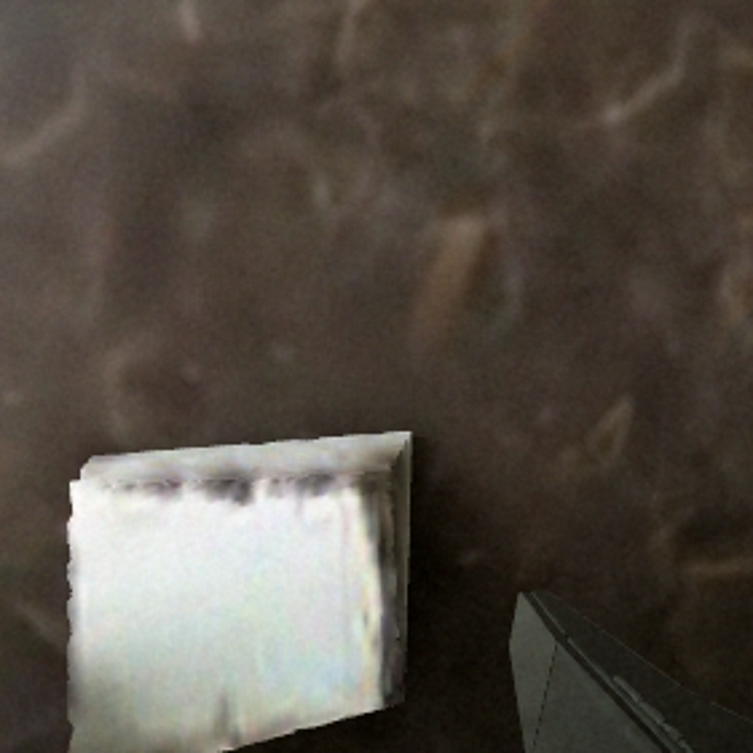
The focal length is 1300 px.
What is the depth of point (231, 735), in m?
0.137
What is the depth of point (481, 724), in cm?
16.6
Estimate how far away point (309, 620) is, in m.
0.140
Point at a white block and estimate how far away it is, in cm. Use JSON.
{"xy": [210, 601], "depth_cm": 14.1}
